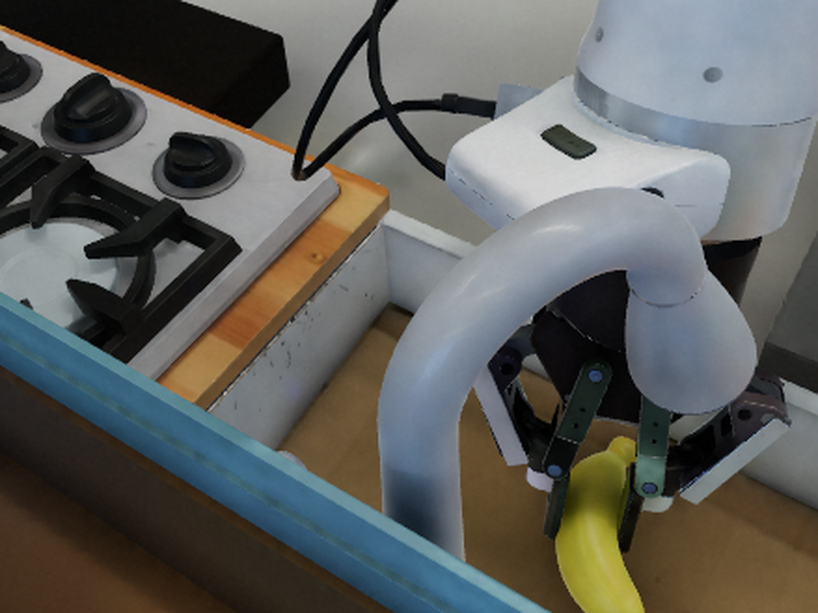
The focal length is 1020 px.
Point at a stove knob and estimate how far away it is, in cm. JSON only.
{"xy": [75, 118], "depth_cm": 56.2}
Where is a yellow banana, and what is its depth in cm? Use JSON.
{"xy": [600, 490], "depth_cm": 47.0}
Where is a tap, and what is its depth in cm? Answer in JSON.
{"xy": [485, 300], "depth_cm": 22.1}
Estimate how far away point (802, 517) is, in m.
0.495
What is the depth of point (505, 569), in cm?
49.6
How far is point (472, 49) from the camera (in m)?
1.601
